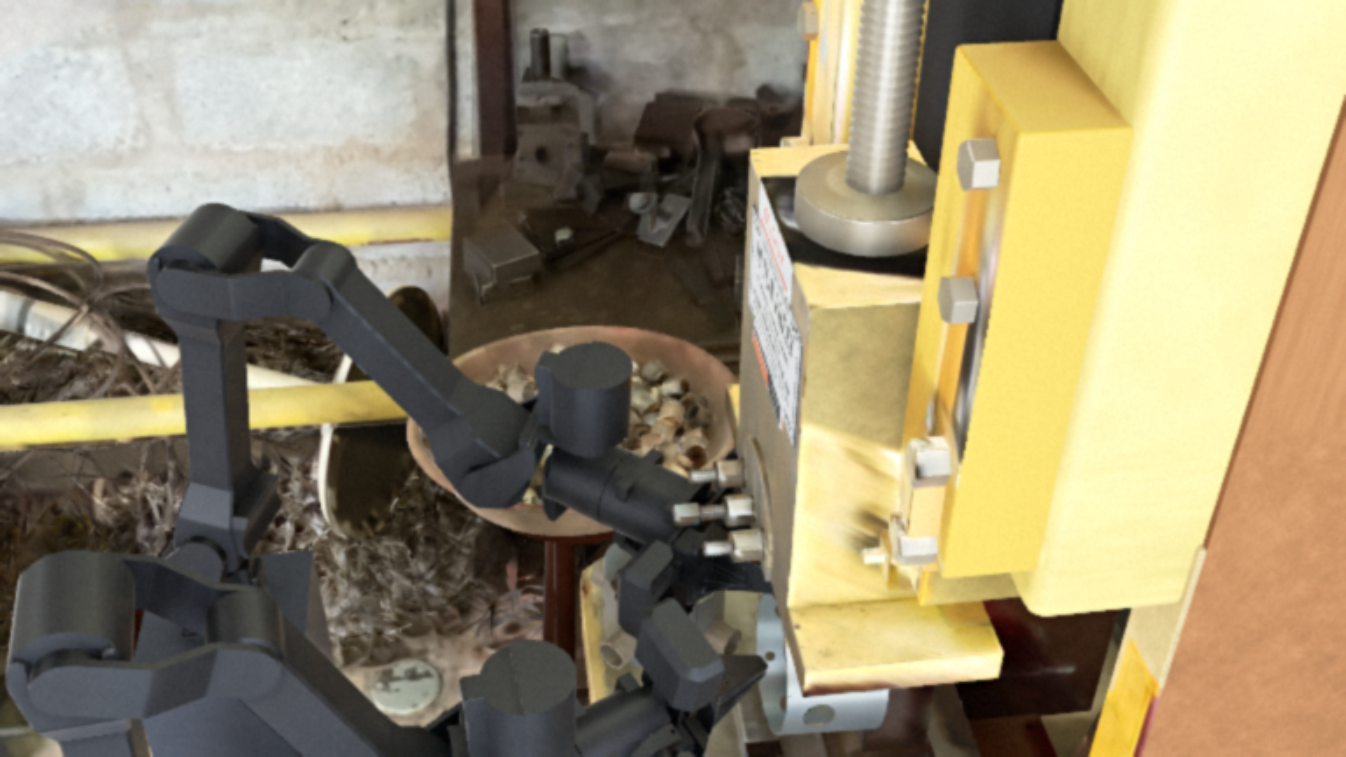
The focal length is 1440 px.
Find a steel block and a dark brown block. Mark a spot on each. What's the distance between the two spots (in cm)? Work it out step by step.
Steel block: at (503, 256), depth ≈ 196.3 cm
Dark brown block: at (668, 148), depth ≈ 223.4 cm
Gap in the image plane ≈ 29.4 cm
Depth gap = 223.4 − 196.3 = 27.1 cm
Distance = √(gap in the image plane² + depth gap²) = √(29.4² + 27.1²) = 40.0 cm
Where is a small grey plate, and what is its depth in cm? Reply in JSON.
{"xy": [640, 221], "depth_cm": 205.5}
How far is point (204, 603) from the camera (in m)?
0.770
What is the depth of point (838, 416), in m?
0.794
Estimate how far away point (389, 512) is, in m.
2.258
